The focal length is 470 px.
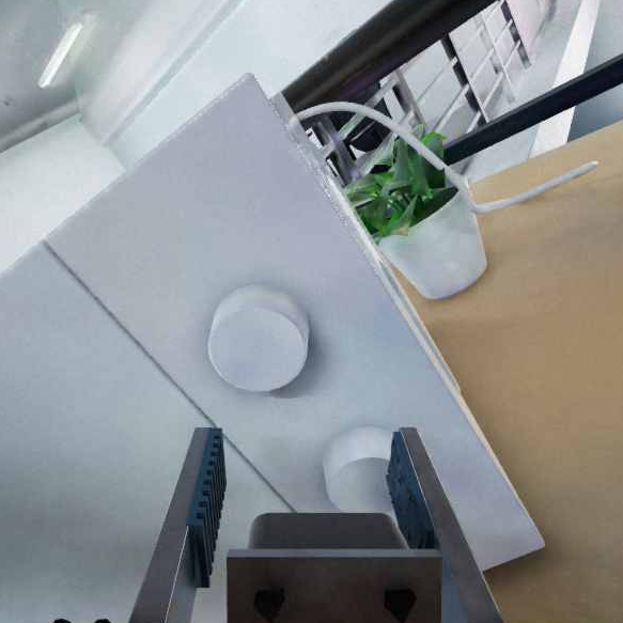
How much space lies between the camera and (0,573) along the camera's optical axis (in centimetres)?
23.1

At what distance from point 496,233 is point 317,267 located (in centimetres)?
46.0

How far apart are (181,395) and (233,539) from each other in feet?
0.285

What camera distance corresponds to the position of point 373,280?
0.173 meters

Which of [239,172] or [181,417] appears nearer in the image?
[239,172]

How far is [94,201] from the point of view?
0.519ft

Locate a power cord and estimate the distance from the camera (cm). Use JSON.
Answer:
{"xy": [536, 190], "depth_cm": 44.9}

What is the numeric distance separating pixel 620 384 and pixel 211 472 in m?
0.286

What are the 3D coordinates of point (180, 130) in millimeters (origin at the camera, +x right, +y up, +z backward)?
(-42, 57, -151)

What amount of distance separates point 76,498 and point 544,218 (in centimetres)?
52.3

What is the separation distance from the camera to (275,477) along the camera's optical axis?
0.686 ft

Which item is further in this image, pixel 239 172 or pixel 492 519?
pixel 492 519

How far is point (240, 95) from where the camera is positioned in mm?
148

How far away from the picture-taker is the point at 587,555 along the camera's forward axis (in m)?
0.235

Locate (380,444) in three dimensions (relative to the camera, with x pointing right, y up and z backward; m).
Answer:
(0.028, -0.055, -0.190)

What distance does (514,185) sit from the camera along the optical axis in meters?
0.651

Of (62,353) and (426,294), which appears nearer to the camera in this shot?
(62,353)

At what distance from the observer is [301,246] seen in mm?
167
